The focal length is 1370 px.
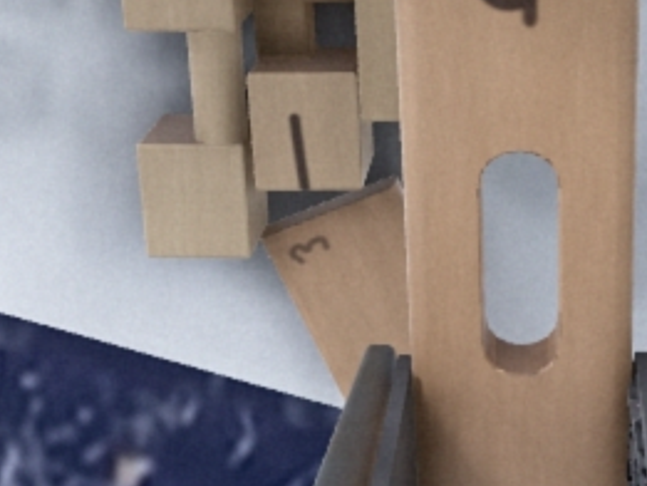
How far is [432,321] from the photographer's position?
17.5 cm

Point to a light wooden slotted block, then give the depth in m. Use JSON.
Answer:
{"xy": [469, 11], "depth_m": 0.159}

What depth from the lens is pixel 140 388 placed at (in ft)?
0.976

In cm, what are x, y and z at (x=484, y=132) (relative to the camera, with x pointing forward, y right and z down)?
(16.4, 1.9, -1.3)

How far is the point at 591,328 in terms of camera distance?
17.2 centimetres

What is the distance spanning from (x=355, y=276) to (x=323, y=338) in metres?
0.015

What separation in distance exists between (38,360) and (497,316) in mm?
96

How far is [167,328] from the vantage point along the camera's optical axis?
11.38 inches

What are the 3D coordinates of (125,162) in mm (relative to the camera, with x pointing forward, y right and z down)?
(276, -38, -16)

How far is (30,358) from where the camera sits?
298mm

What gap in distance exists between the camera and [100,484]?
30.8 centimetres

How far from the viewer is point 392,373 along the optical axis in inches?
7.14

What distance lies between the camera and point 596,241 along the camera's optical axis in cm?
16.8
